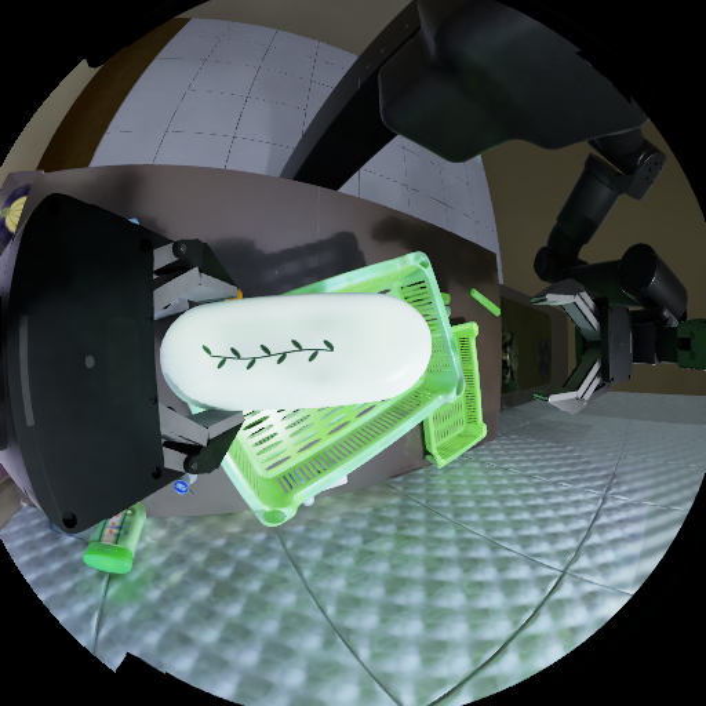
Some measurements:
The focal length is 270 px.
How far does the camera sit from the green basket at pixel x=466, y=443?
611 millimetres.
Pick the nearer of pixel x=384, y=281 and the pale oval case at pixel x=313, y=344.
The pale oval case at pixel x=313, y=344.
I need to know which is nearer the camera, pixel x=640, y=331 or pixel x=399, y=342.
Pixel x=399, y=342.
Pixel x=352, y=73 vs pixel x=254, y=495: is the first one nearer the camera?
No.
